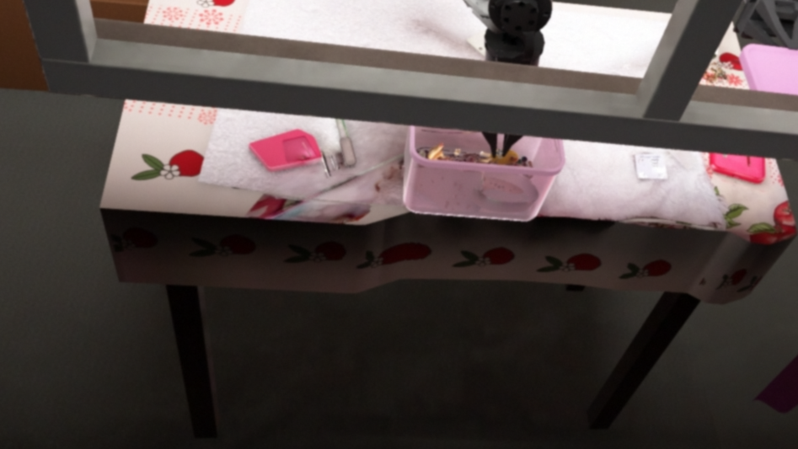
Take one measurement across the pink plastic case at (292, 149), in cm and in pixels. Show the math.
Real span ~ 7.0 cm
Edges: (258, 160), (316, 142)
Apparent span = sqrt((316 - 258)**2 + (160 - 142)**2) = 61 px
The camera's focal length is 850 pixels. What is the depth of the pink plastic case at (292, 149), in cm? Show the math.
Depth = focal length * real span / apparent span = 850 * 7.0 / 61 = 97.5 cm
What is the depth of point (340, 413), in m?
1.578
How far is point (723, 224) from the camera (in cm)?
108.5
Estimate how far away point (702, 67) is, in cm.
68.5
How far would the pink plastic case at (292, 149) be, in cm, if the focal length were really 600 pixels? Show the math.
Depth = focal length * real span / apparent span = 600 * 7.0 / 61 = 68.9 cm
